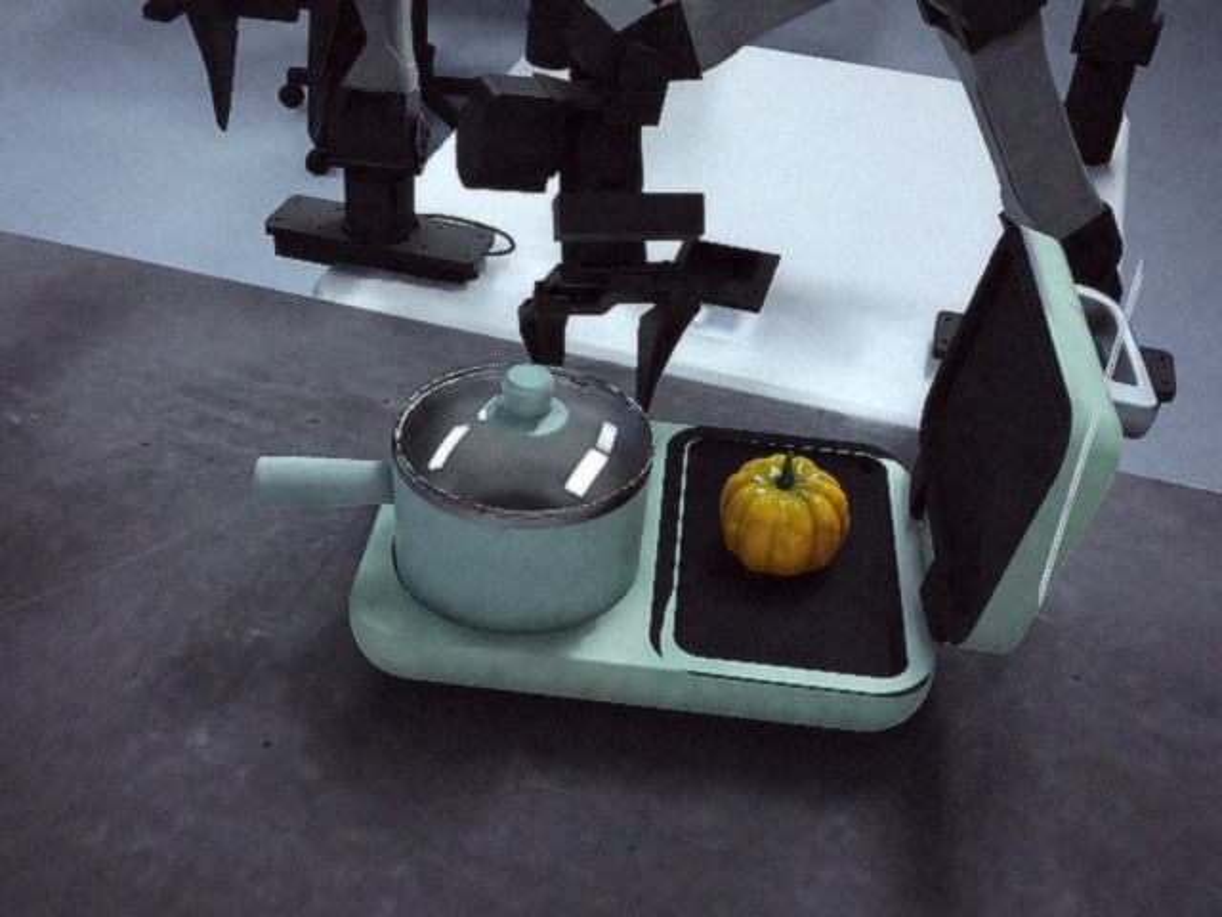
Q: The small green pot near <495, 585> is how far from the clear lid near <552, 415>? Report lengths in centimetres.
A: 10.6
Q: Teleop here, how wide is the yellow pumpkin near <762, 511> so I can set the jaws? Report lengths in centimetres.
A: 8.2
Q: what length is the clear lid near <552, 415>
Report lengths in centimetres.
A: 15.5
